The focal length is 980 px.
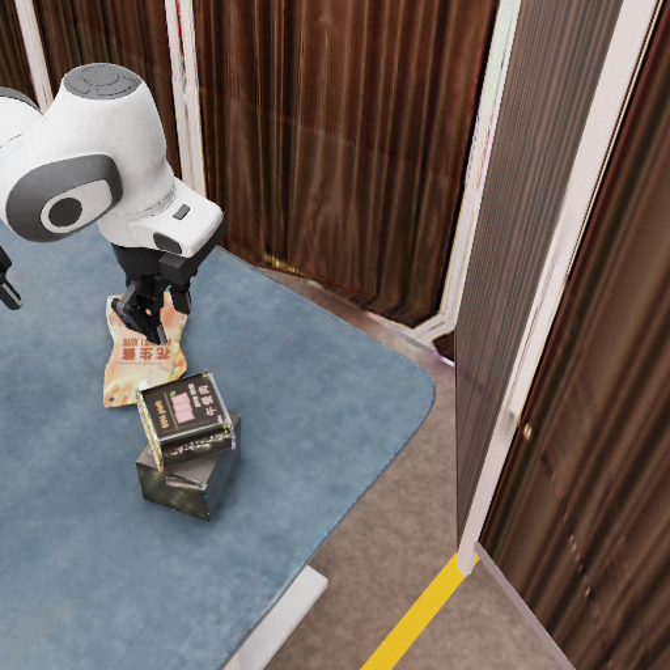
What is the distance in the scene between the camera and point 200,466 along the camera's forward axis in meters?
1.12

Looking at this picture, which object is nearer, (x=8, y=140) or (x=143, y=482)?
(x=8, y=140)

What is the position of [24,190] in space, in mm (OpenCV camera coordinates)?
(-276, -129, 868)

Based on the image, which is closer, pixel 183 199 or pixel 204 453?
pixel 183 199

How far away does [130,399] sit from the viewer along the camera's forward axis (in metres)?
1.27

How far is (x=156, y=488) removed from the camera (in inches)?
45.54

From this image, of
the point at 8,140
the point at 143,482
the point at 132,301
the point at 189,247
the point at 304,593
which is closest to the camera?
the point at 8,140

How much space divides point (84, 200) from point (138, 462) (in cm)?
35.0

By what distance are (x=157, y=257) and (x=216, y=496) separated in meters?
0.32

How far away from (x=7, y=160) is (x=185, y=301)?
1.046 ft

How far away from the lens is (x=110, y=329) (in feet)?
4.41

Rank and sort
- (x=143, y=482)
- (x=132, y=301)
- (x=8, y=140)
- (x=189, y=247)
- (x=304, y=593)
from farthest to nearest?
(x=304, y=593) > (x=143, y=482) > (x=132, y=301) > (x=189, y=247) > (x=8, y=140)

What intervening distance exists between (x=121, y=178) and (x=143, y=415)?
308mm

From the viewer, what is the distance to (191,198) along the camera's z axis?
1.00m

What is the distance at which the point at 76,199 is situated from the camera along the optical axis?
89.2cm

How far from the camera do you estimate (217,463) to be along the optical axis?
1.13 m

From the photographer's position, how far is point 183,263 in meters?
0.98

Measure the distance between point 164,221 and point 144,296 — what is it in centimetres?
15.0

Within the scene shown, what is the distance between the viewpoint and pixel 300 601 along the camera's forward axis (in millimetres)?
1843

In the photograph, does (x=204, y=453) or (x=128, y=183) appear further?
(x=204, y=453)

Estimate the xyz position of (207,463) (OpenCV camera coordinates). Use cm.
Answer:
(-14.7, 14.8, 112.2)

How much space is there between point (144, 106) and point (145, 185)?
0.08 metres

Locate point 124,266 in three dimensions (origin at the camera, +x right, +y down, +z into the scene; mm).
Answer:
(-223, -73, 1039)
